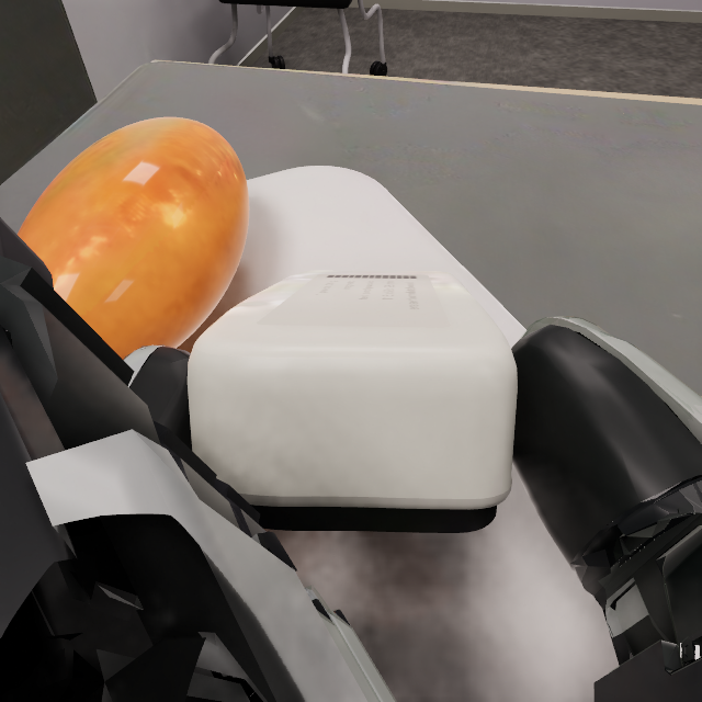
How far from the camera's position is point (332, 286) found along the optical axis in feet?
0.459

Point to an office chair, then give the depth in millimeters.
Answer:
(340, 4), 1695 millimeters

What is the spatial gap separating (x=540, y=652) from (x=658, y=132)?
0.474 metres

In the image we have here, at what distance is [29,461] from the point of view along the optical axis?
0.018m

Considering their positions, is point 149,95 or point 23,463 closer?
point 23,463

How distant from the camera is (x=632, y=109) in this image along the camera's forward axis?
0.500 meters

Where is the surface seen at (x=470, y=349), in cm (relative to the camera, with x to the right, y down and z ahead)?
(1.7, 0.0, 7.9)

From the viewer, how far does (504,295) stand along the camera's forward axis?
34.0 cm

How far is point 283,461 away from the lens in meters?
0.081

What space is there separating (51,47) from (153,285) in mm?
696

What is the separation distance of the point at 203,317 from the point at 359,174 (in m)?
0.125

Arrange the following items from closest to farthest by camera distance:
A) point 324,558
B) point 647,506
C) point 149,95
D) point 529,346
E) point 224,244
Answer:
point 647,506 < point 529,346 < point 324,558 < point 224,244 < point 149,95

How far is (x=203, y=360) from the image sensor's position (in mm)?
82

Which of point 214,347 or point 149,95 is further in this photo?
point 149,95

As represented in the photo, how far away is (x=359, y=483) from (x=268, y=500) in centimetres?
1.4

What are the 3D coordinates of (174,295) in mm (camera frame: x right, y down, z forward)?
(-49, -15, 159)

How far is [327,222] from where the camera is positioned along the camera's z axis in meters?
0.241

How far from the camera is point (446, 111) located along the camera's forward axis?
19.86 inches
